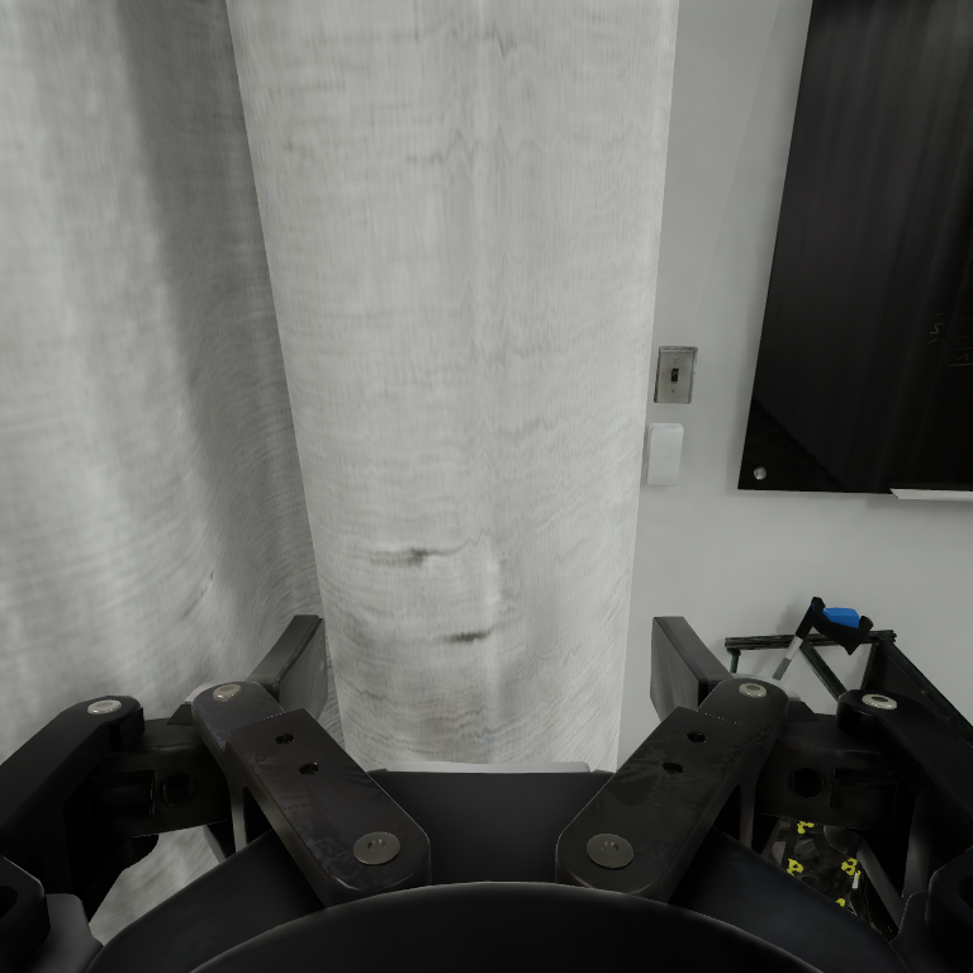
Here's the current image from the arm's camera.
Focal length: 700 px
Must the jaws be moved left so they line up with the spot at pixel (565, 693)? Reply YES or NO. NO.
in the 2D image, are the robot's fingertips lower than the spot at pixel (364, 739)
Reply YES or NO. NO.
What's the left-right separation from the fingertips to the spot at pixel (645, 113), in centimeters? About 3.6 centimeters to the right, I think.
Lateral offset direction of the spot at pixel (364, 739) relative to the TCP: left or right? Pretty sure it's left.
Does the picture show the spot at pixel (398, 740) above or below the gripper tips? The spot at pixel (398, 740) appears below the gripper tips in the picture.
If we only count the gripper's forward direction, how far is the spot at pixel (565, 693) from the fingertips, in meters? Close to 0.027 meters.
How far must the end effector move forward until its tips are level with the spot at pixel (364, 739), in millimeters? Something like 12 millimeters.
